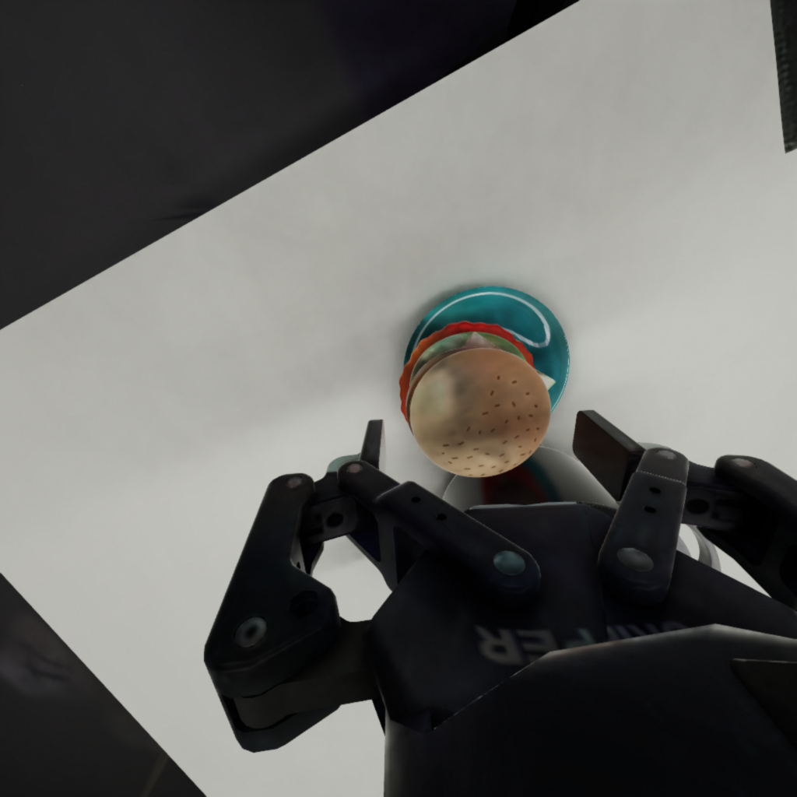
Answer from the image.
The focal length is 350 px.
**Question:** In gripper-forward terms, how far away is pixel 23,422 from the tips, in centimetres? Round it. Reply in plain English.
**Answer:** 7 cm ahead.

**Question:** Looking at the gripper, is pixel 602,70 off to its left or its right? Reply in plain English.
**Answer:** Right, no doubt.

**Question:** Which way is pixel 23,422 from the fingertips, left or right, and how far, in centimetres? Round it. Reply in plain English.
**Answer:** Should be 30 cm to the left.

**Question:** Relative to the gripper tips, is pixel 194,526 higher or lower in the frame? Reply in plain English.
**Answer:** In the frame, pixel 194,526 appears lower than the gripper tips.

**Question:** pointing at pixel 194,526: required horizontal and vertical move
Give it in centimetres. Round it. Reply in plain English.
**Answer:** Move 19 cm to the left and 12 cm down to align with pixel 194,526.

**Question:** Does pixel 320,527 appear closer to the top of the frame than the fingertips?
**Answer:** No.

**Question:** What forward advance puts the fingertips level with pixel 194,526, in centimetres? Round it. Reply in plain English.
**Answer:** 6 cm in the pointing direction.

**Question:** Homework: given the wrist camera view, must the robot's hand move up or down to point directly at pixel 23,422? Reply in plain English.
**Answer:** Down.

